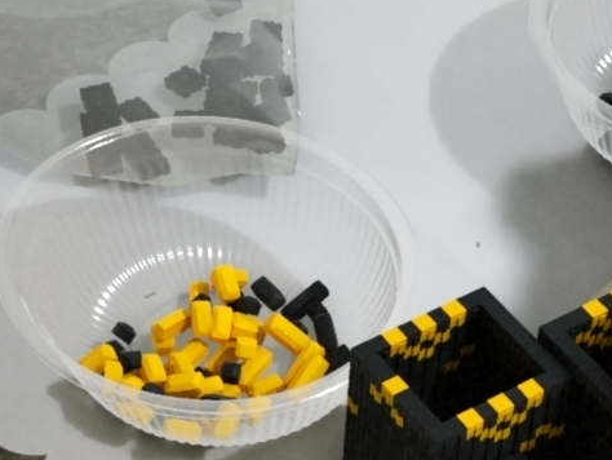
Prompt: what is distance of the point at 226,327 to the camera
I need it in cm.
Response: 95.5 cm

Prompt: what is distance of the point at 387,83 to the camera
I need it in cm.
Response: 109.7 cm

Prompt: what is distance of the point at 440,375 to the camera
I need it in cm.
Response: 90.0 cm

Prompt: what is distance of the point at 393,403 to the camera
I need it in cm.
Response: 85.3 cm

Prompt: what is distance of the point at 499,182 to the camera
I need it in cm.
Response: 105.0 cm

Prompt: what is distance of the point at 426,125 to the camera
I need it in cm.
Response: 107.6 cm

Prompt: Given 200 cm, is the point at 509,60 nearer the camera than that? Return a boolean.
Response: True

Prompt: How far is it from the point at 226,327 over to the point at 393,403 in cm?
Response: 12.3 cm

